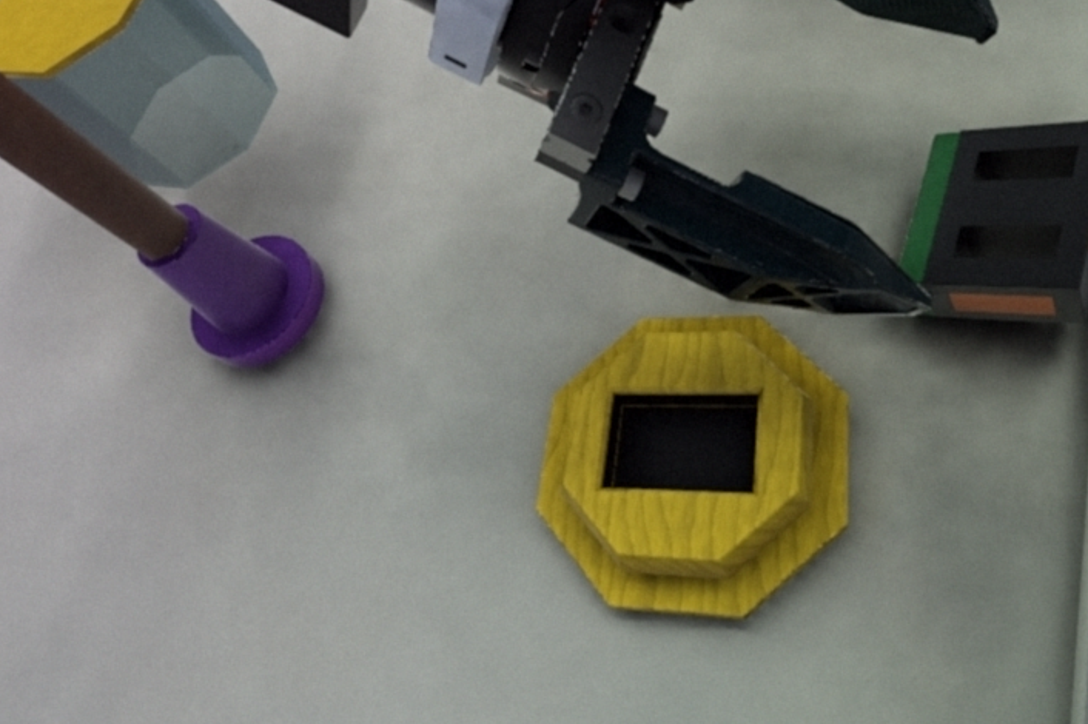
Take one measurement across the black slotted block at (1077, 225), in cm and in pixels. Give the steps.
Real size ≈ 4.9 cm
Edges: (1077, 121), (1077, 323)
Apparent size = 323 − 121 = 202 px
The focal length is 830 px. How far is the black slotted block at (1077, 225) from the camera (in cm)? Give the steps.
Distance from the camera = focal length × real size / apparent size = 830 × 4.9 / 202 = 20.1 cm
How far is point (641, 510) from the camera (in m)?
0.195
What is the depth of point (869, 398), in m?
0.207
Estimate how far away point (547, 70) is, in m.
0.163
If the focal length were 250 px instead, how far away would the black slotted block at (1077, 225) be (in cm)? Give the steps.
Distance from the camera = focal length × real size / apparent size = 250 × 4.9 / 202 = 6.1 cm
